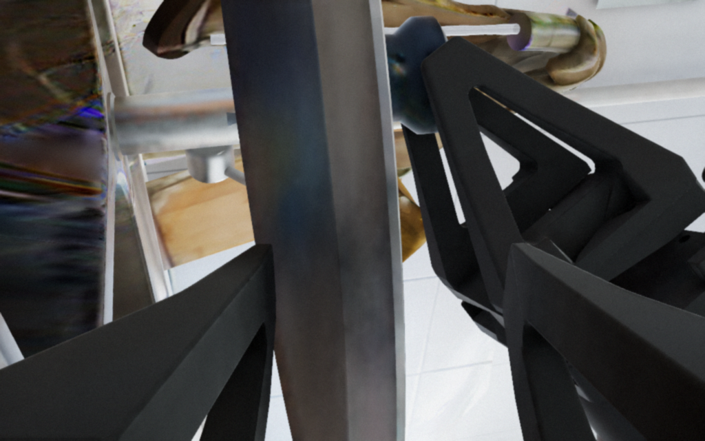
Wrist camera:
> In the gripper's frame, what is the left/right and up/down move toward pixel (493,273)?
Right 0.034 metres, then down 0.048 metres.
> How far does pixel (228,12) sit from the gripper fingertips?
0.255 metres.
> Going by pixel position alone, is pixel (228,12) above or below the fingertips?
Above.
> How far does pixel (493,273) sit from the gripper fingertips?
0.091 metres.
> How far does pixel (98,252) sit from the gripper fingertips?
0.386 metres.
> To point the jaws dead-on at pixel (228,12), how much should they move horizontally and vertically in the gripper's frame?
Left 0.064 metres, then down 0.019 metres.
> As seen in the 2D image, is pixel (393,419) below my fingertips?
Yes.
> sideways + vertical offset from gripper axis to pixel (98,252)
Left 0.168 metres, then down 0.184 metres.
